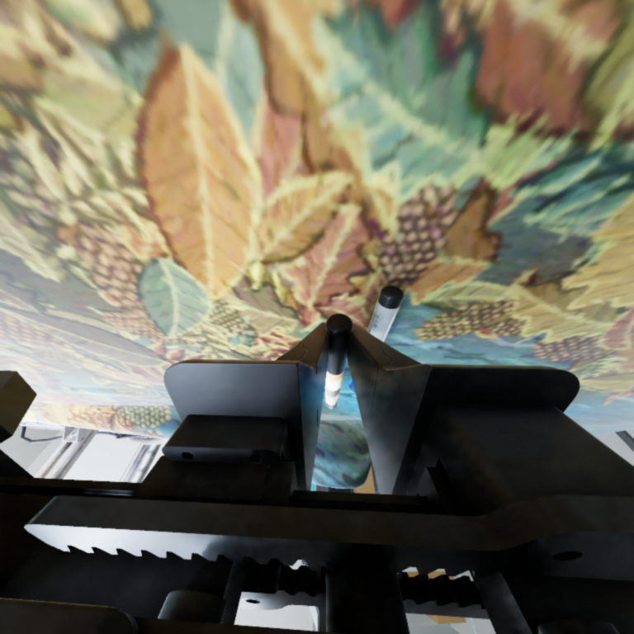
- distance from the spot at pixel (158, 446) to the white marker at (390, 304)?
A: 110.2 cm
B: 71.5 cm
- B
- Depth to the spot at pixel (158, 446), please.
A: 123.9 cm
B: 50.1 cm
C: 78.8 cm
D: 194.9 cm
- B
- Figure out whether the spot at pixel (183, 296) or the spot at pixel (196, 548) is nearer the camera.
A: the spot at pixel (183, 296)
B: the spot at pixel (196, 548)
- B
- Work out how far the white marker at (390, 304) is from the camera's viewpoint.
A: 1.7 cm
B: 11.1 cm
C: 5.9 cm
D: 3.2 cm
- B
